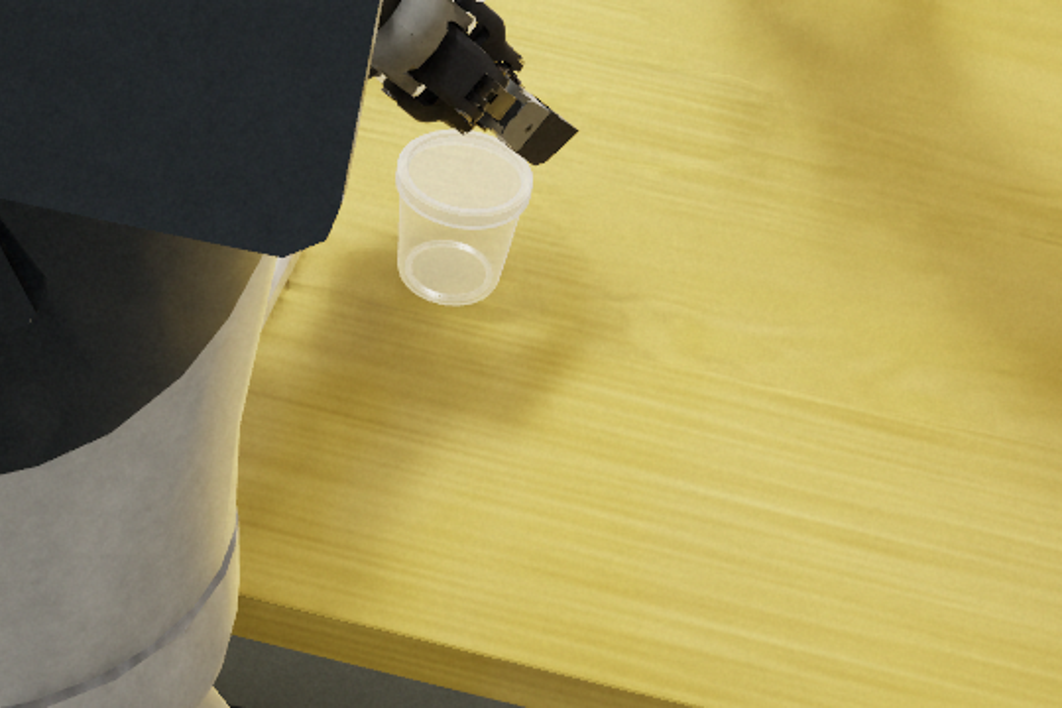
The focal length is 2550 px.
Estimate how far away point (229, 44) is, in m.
0.428
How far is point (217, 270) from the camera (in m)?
0.623
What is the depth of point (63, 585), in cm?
65.1
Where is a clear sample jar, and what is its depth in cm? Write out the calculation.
Position in the image: (461, 242)
Edges: (399, 217), (519, 217)
Span in the image = 519 - 399 = 120 px
Real span ~ 5.1 cm
Depth = focal length * real span / span in the image = 2550 * 5.1 / 120 = 108.4 cm
